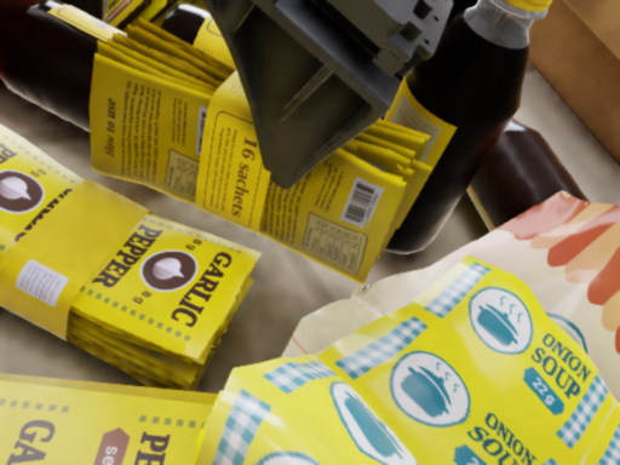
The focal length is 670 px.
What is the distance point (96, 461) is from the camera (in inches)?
7.87

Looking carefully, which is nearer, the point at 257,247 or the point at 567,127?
the point at 257,247

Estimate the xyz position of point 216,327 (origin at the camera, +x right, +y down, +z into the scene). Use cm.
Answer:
(-3.9, 3.9, 27.5)

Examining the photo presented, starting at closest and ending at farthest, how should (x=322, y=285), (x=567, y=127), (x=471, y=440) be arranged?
(x=471, y=440) → (x=322, y=285) → (x=567, y=127)

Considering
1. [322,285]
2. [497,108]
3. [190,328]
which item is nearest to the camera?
[190,328]

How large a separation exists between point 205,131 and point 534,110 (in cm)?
35.4

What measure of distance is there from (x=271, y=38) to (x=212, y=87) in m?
0.05

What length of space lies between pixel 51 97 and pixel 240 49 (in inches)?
6.27

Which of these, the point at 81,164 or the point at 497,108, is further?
the point at 81,164

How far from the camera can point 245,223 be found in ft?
1.03

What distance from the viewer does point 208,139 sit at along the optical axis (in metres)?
0.29

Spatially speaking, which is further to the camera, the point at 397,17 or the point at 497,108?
the point at 497,108

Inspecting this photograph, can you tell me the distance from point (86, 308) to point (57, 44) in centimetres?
15.4

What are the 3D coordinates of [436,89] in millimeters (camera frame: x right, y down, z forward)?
(60, -68, 313)

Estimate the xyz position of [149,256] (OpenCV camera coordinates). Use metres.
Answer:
(-0.070, 0.010, 0.291)

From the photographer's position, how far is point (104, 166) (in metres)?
0.32

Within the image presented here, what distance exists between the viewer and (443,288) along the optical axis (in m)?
0.29

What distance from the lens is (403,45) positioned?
21.5cm

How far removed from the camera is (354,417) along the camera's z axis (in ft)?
0.59

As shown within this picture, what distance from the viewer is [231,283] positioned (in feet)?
0.95

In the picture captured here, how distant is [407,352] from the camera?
0.811 ft

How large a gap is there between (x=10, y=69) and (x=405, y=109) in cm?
21.0
